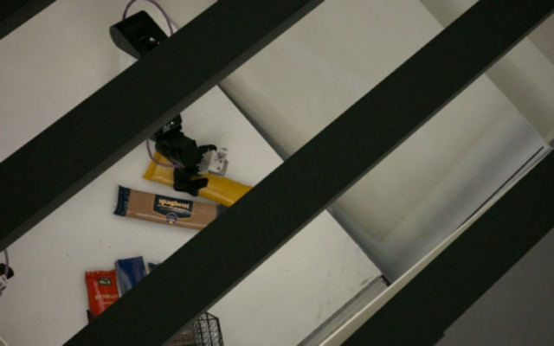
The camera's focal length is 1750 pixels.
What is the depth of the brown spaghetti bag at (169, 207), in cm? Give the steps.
Physical size: about 7.3 cm
Opposite edges: (166, 224), (172, 197)
Size in the image = sqrt((172 - 166)^2 + (224 - 197)^2) = 28 px
Distance from the camera = focal length * physical size / size in the image = 1750 * 7.3 / 28 = 456.2 cm
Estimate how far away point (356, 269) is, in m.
4.541
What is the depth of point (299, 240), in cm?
452.7
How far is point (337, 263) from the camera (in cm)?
453.2
